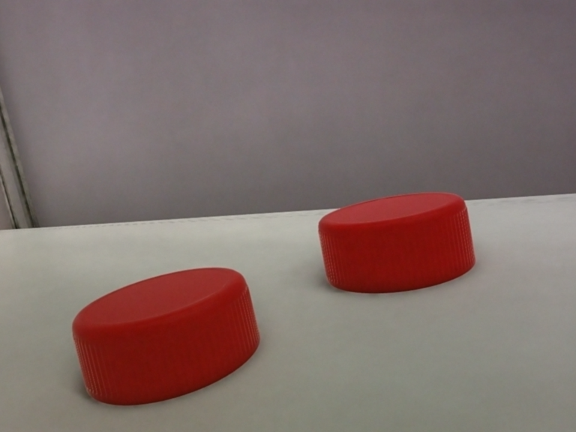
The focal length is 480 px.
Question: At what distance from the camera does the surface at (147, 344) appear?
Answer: 6.7 centimetres.

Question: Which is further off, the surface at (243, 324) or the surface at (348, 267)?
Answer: The surface at (348, 267).

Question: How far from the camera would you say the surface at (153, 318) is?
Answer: 6.8 centimetres.

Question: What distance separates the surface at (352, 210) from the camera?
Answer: 11.1 centimetres.

